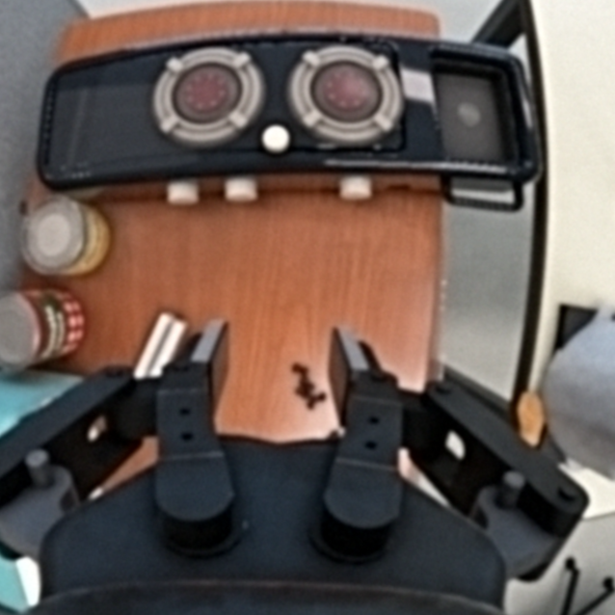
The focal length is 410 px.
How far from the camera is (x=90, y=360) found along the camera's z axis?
0.366 m

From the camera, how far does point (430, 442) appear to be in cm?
11.0

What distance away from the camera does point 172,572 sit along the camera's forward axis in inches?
1.98

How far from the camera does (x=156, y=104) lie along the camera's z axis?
0.957 feet

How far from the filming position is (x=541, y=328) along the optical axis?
0.376m

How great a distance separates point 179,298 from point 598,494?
54.5cm

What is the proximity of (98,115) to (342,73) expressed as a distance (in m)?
0.207

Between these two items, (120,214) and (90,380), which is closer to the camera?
(90,380)

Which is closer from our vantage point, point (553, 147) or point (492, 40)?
point (553, 147)

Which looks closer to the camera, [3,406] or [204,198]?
[3,406]

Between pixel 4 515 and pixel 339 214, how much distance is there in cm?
34.4

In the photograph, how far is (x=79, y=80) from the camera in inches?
11.48

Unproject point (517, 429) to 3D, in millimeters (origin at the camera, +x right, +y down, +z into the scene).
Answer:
(222, 125, 382)

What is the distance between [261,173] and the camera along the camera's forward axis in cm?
30.9

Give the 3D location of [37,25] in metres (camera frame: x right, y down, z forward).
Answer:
(-0.277, -0.304, 0.296)

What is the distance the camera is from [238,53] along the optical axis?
0.295 m

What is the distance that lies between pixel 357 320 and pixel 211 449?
1.009 ft
